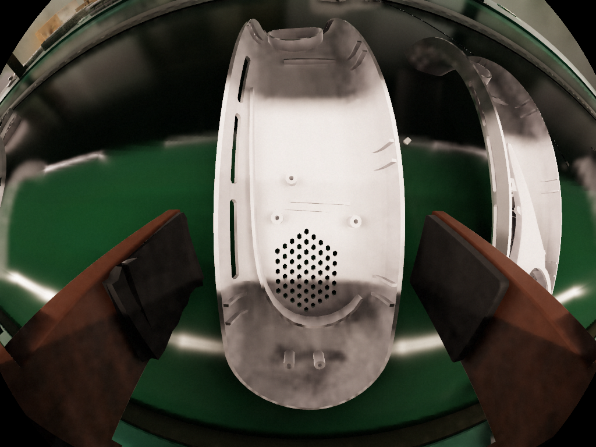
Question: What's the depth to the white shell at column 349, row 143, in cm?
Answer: 7.6cm

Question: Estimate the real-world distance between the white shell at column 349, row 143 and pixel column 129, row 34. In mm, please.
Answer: 376mm

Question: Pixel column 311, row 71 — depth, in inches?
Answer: 3.2in

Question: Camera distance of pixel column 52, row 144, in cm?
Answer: 12.5cm

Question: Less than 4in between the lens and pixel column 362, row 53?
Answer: Yes

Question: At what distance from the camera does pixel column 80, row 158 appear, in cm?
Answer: 11.4cm

